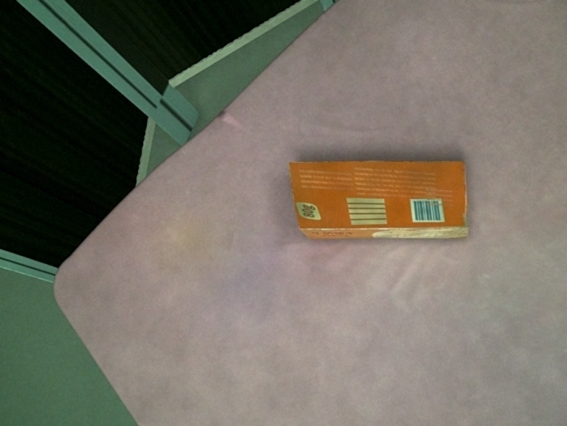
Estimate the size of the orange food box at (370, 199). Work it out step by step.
Actual span: about 21.0 cm
Opposite edges: (293, 199), (467, 199)
Span in the image = 467 - 293 = 174 px
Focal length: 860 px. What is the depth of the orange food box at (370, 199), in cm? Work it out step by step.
Distance from the camera = focal length * actual span / span in the image = 860 * 21.0 / 174 = 103.8 cm
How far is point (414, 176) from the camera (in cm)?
103.3
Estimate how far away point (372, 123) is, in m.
1.109
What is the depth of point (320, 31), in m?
1.149
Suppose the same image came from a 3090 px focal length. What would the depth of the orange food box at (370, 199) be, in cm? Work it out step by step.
Distance from the camera = focal length * actual span / span in the image = 3090 * 21.0 / 174 = 372.9 cm
